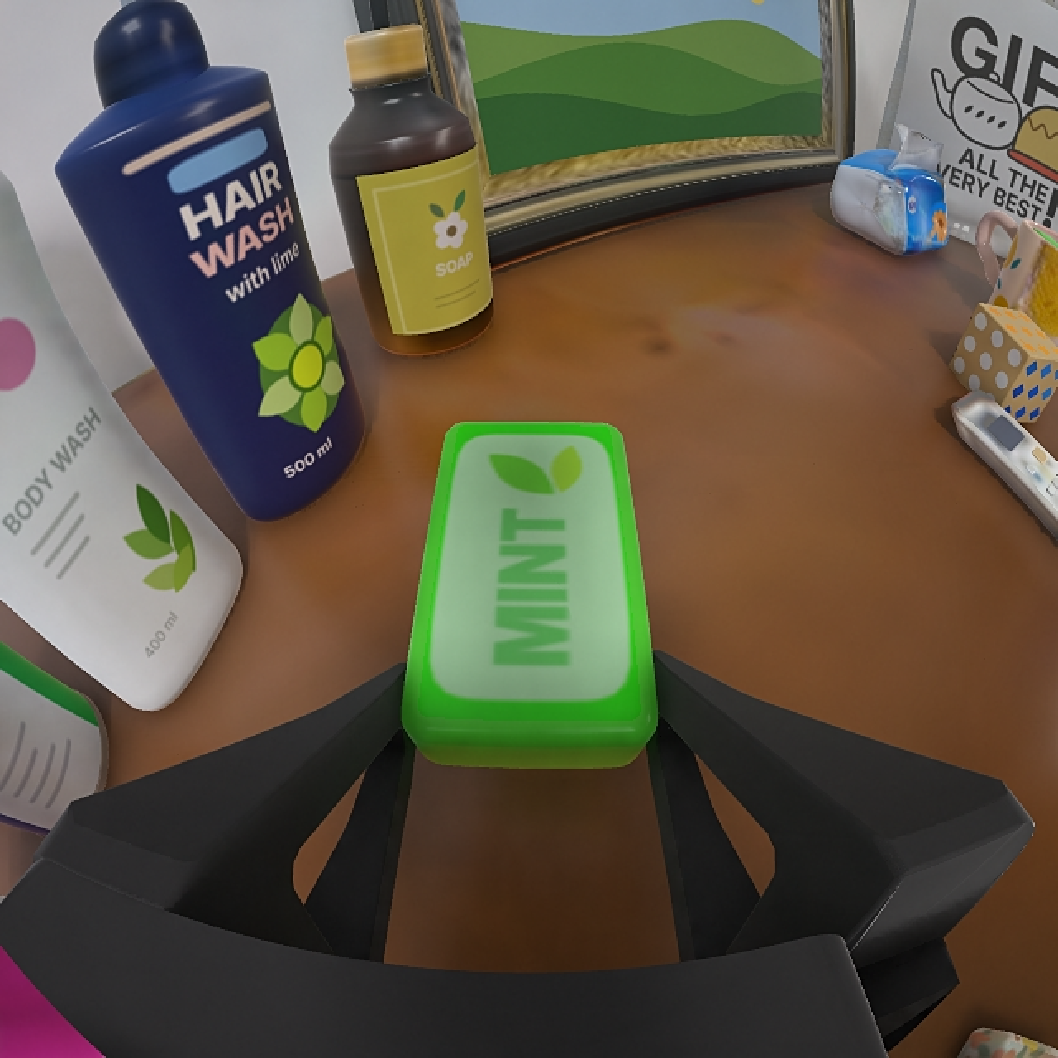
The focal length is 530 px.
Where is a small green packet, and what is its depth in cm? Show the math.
Location: (518, 595)
Endpoints: (416, 595), (646, 595)
Apparent size = 646 − 416 = 230 px
Real size ≈ 4.6 cm
Depth = focal length × real size / apparent size = 530 × 4.6 / 230 = 10.6 cm
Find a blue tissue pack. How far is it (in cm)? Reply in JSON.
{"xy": [876, 189], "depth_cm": 34.1}
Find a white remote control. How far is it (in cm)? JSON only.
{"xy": [1025, 455], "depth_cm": 20.0}
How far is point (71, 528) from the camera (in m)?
0.112
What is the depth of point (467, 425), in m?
0.138
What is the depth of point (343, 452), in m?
0.219
